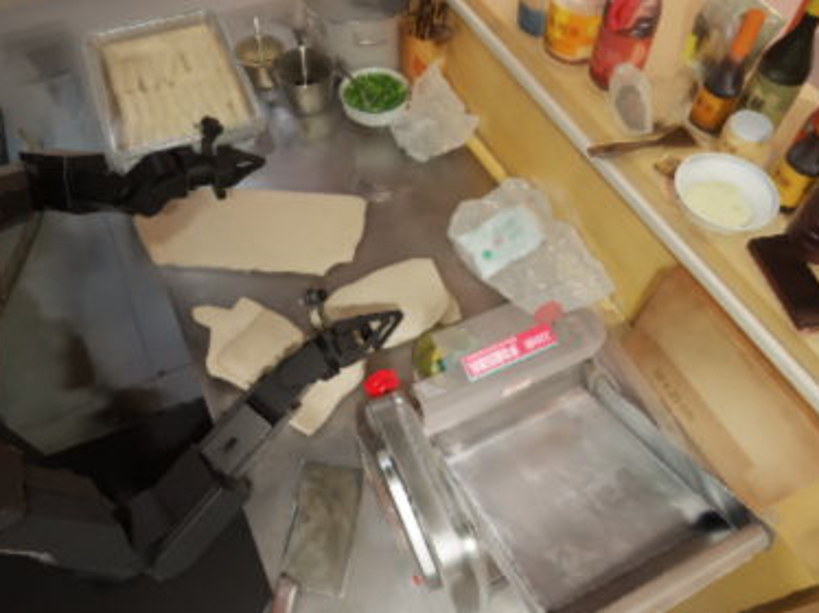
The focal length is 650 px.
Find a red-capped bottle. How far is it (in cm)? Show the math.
Position in the image: (629, 33)
Endpoints: (604, 1), (658, 19)
Size in pixels = √((658 − 604)² + (19 − 1)²) = 57 px
Physical size ≈ 10.1 cm
Distance from the camera = focal length × physical size ÷ size in pixels = 650 × 10.1 ÷ 57 = 115.2 cm
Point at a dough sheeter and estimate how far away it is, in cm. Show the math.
Position in the image: (590, 511)
Endpoints: (407, 560), (663, 404)
Size in pixels = √((663 − 407)² + (560 − 404)²) = 300 px
Physical size ≈ 37.1 cm
Distance from the camera = focal length × physical size ÷ size in pixels = 650 × 37.1 ÷ 300 = 80.4 cm
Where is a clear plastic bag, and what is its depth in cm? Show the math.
Position in the image: (432, 103)
Endpoints: (397, 142), (457, 96)
Size in pixels = √((457 − 397)² + (142 − 96)²) = 76 px
Physical size ≈ 17.7 cm
Distance from the camera = focal length × physical size ÷ size in pixels = 650 × 17.7 ÷ 76 = 151.4 cm
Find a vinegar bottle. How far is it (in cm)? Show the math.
Position in the image: (774, 95)
Endpoints: (769, 47), (810, 72)
Size in pixels = √((810 − 769)² + (72 − 47)²) = 48 px
Physical size ≈ 7.6 cm
Distance from the camera = focal length × physical size ÷ size in pixels = 650 × 7.6 ÷ 48 = 102.9 cm
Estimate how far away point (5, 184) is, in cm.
102.0
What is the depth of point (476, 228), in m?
1.413
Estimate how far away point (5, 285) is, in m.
2.190
